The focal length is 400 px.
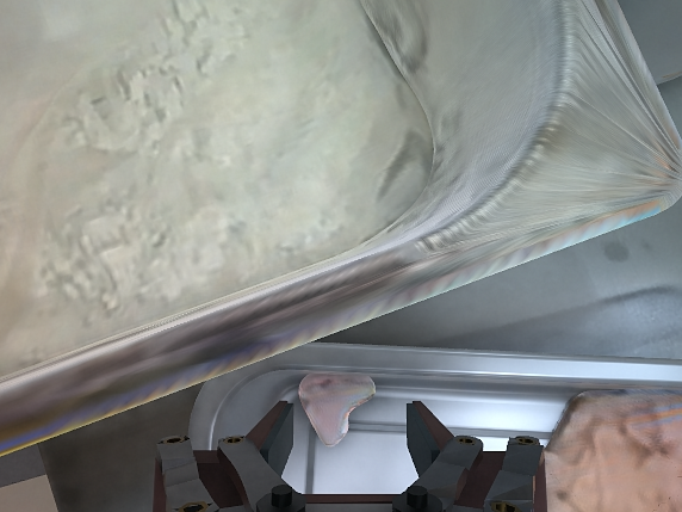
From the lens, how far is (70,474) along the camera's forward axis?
0.225 metres

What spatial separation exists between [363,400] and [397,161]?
4.79 inches

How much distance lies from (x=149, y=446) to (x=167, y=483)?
0.150 metres

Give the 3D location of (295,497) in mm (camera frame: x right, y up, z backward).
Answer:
(-10, -52, -88)

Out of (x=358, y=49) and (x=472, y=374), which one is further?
(x=358, y=49)

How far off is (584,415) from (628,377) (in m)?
0.045

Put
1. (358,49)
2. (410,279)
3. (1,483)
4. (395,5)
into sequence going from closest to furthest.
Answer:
(410,279) < (395,5) < (358,49) < (1,483)

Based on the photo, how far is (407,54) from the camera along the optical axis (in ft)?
0.588

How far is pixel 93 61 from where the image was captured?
22.4 centimetres

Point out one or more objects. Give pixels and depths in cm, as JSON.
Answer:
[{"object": "large off-white tub", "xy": [586, 118], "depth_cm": 9.0}]

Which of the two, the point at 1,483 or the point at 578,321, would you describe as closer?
the point at 578,321

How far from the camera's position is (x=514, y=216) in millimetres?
88

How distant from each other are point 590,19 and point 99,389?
5.44 inches

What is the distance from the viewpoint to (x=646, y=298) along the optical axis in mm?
227

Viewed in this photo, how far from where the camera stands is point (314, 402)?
20.9 cm

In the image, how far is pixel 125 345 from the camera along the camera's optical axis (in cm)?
9.0

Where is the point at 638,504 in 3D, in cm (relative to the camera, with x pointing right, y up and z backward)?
(14.7, -12.2, -19.7)

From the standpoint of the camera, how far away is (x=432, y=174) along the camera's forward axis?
16.5cm
